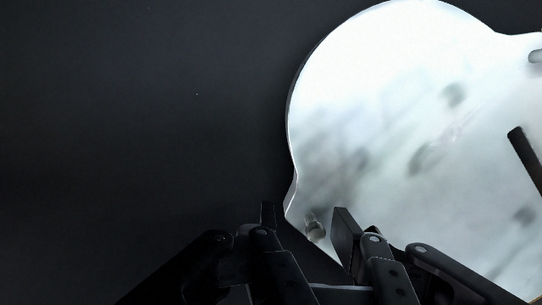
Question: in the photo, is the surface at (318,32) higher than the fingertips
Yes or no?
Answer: Yes.

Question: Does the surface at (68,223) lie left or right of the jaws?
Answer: left

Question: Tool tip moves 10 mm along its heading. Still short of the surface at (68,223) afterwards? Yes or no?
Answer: Yes.

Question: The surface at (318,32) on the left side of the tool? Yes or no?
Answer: No.

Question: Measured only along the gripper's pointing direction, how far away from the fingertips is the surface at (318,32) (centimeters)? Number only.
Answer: 2.9

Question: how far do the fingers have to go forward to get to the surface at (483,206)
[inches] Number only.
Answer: 0.3

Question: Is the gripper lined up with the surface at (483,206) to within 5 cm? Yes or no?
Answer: No.

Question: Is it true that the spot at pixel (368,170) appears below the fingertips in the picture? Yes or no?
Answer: No.

